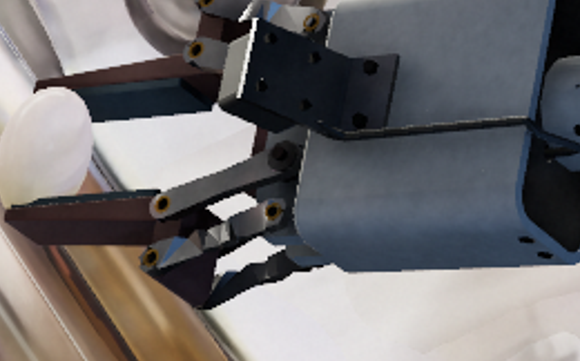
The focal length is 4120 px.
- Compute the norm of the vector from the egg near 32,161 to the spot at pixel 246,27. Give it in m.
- 0.08 m
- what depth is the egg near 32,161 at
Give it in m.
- 1.32 m
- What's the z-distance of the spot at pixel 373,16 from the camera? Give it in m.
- 1.27 m
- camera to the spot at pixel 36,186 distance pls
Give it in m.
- 1.32 m
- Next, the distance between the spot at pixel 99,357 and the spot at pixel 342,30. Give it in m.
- 0.37 m
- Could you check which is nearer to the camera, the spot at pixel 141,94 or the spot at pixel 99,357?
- the spot at pixel 141,94
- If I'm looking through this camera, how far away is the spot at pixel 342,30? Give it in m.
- 1.27 m
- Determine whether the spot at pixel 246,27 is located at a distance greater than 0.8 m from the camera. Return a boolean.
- true
